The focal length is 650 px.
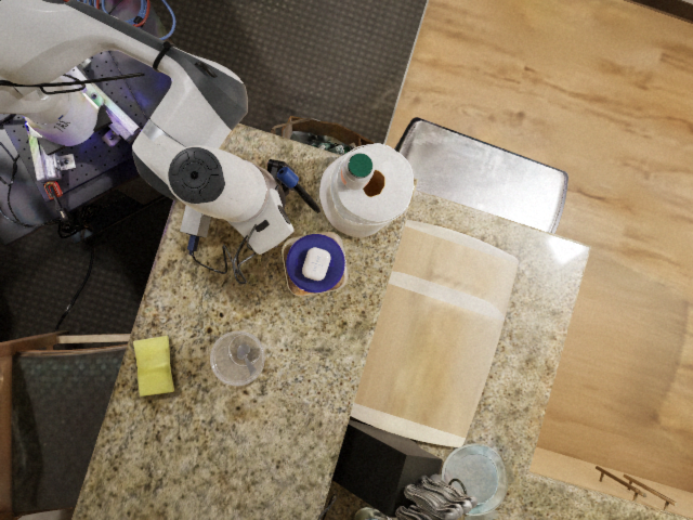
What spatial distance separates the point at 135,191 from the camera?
79.88 inches

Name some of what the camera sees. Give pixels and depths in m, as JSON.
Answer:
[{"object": "yellow sponge", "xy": [154, 365], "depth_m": 1.352}, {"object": "pill box", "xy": [314, 269], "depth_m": 1.213}, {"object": "white paper towel roll", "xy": [379, 196], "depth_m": 1.142}]

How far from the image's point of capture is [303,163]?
141.7cm

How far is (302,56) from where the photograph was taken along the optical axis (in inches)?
94.08

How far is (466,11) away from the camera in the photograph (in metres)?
2.456

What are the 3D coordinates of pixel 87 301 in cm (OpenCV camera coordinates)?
(-91.7, 14.7, 228.5)

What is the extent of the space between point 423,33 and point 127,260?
1.382 metres

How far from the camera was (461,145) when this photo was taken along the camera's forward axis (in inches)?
69.97

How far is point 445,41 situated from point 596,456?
1.656m

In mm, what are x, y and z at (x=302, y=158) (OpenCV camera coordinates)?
(-96, -222, 1417)

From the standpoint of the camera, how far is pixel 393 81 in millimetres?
2413

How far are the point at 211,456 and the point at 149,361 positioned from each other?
241 mm

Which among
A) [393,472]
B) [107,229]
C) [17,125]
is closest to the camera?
[393,472]

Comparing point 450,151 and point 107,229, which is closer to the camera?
point 450,151

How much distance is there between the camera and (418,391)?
59.08 inches

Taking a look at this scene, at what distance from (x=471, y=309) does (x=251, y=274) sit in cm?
52.1

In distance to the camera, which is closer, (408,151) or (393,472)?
(393,472)

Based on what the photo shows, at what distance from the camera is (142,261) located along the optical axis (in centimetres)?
230.7
